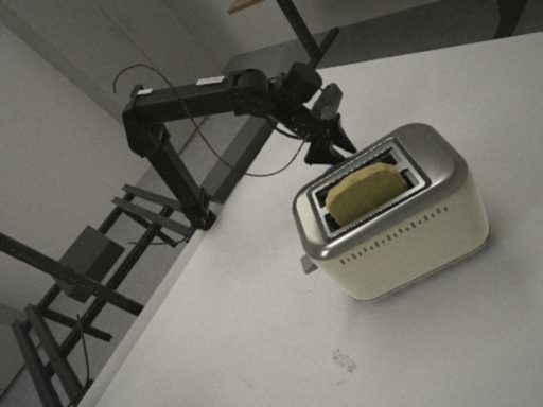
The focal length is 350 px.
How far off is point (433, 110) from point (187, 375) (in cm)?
75.9

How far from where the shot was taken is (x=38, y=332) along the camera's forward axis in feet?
4.107

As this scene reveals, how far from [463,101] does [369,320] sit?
487mm

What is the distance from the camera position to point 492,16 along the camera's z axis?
76.05 inches

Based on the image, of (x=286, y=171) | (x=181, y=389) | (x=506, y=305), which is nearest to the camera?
(x=506, y=305)

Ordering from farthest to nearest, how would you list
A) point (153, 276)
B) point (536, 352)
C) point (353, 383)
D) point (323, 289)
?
point (153, 276), point (323, 289), point (353, 383), point (536, 352)

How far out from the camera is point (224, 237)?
91.9 cm

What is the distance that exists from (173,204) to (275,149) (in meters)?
0.480

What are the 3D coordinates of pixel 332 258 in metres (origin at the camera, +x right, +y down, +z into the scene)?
(0.081, 0.072, 0.469)

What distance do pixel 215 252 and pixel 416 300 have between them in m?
0.509

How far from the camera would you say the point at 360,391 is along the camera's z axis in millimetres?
524

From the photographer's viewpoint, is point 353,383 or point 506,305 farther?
point 353,383

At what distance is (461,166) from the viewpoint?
430 millimetres

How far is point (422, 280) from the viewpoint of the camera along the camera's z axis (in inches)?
22.24

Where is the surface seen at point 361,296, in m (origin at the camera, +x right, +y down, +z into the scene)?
(0.140, 0.145, 0.555)

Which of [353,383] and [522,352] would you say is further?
[353,383]

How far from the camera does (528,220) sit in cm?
52.6

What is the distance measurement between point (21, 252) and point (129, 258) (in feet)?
1.622

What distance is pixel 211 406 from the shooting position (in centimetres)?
65.4

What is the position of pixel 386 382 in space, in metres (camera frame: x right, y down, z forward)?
(0.166, 0.258, 0.511)

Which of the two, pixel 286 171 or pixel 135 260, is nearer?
pixel 286 171

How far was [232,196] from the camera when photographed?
39.55 inches

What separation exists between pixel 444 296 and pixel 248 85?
474 mm
